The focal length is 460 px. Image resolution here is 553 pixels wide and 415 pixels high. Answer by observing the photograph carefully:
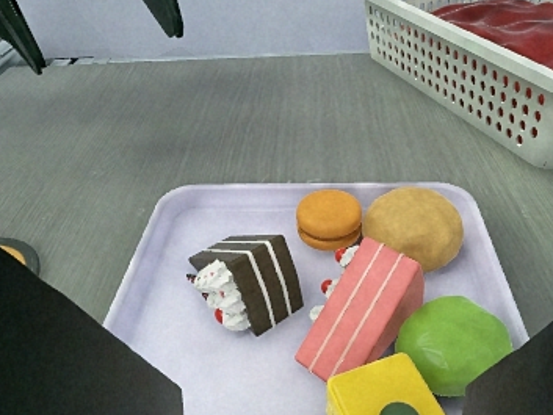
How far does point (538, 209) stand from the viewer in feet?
0.973

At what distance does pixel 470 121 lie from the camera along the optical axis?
1.271 feet

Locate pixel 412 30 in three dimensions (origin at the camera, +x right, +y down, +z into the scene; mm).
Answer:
(124, -160, 419)

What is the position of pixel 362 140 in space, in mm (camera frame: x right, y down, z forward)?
(72, -56, 381)

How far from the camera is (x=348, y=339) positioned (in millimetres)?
209

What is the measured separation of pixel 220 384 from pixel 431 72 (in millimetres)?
341

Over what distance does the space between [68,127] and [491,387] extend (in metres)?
0.435

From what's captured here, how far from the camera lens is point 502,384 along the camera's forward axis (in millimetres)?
68

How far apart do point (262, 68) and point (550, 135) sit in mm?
305

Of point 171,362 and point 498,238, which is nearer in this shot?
point 171,362

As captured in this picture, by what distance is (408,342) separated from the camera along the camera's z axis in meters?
0.196

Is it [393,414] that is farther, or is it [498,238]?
[498,238]

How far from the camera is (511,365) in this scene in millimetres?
65

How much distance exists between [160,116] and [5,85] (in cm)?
20.0

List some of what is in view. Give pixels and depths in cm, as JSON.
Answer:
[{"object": "orange round toy", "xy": [332, 223], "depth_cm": 26.5}]

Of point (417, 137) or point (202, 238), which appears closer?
point (202, 238)

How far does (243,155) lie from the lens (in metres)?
0.375

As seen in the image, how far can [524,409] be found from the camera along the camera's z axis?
6.1 centimetres
